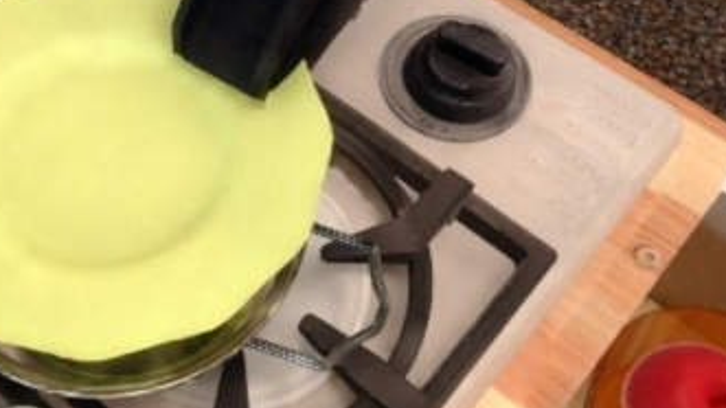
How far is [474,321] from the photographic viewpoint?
24.2cm

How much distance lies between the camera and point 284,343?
0.731 feet

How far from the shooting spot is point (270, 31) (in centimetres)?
17.3

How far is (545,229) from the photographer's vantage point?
0.259 m

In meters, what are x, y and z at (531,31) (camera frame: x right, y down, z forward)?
(0.054, -0.058, 0.291)

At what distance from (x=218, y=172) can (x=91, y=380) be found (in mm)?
69

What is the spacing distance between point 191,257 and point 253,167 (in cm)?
2.4

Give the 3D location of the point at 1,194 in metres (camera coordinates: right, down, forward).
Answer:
(-0.081, -0.002, 0.165)

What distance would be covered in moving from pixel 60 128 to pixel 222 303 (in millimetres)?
58

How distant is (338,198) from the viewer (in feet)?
0.828

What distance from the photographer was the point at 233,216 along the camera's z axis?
0.166 meters

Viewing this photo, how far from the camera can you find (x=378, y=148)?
0.252 m

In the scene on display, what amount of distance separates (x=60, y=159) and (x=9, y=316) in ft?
0.128

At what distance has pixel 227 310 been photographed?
15.6 cm

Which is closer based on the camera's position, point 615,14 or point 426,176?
point 426,176
